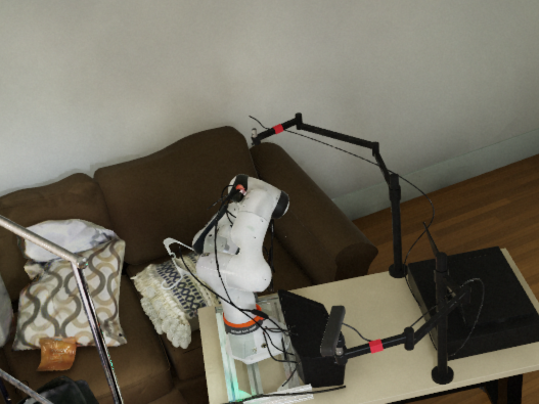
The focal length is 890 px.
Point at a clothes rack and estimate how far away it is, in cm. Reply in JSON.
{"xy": [84, 294], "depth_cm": 220.8}
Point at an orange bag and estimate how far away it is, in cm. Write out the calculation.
Position in the image: (58, 351)
Endpoints: (41, 354), (74, 354)
Apparent size = 74 - 41 = 33 px
Actual size ≈ 12.9 cm
Distance from the camera = focal length * actual size / apparent size = 890 * 12.9 / 33 = 347.9 cm
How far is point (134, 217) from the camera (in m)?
3.896
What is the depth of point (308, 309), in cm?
306.7
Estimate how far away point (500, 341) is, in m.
3.043
